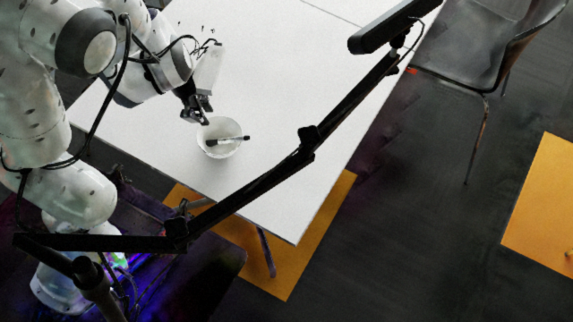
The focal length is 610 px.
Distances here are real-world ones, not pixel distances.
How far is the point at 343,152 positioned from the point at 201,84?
504 mm

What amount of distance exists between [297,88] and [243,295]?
0.84 metres

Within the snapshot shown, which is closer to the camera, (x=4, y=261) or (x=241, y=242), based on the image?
(x=4, y=261)

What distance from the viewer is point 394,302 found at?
2.24 m

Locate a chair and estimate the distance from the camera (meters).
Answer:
(453, 56), 2.304 meters

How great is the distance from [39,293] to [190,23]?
95.8 cm

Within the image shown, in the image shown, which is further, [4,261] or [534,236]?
[534,236]

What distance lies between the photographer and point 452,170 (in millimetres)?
2545

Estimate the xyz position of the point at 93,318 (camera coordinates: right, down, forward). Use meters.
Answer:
(-0.430, 0.352, 1.364)

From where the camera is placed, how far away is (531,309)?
2.25 m

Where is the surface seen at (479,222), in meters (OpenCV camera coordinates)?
(0.766, 0.243, 2.427)

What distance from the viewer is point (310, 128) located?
0.85m

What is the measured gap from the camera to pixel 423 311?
7.309 feet

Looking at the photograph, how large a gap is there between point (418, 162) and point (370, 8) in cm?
80.5

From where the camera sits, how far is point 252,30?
6.295 ft

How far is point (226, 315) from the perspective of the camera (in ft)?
7.17

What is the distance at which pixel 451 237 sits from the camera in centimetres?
238.7

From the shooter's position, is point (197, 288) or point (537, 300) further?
point (537, 300)
